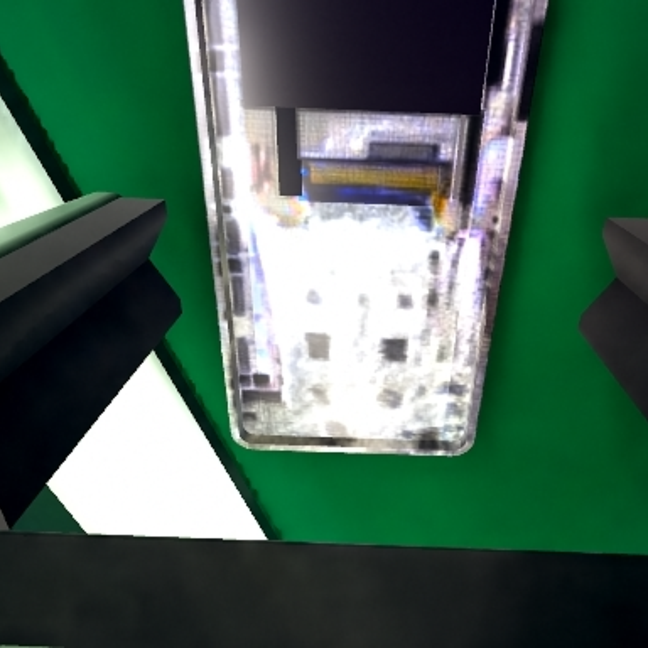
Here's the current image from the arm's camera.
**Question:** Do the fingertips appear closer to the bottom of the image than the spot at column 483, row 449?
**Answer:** No.

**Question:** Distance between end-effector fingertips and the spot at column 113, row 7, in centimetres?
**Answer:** 6 cm.

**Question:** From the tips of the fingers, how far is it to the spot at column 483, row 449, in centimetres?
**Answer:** 7 cm.

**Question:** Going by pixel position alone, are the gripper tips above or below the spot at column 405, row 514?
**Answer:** Above.

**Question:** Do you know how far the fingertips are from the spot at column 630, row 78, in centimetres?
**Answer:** 6 cm.

